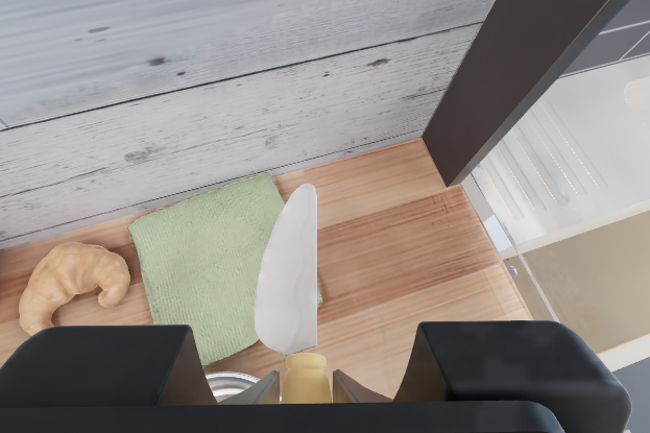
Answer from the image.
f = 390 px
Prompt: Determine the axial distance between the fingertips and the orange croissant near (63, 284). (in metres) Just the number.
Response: 0.088

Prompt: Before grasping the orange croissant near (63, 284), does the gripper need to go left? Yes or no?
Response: yes

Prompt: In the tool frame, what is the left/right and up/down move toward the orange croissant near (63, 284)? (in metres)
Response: left 0.146, then down 0.025

